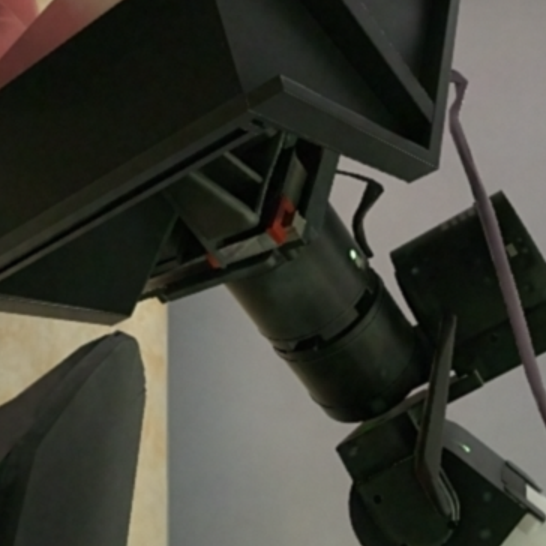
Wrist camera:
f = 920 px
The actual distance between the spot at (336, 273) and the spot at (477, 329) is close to 2.6 in.
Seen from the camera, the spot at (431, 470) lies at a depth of 14.5 in.
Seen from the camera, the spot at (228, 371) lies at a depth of 33.7 in.
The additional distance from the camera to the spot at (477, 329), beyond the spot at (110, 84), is 7.2 in.
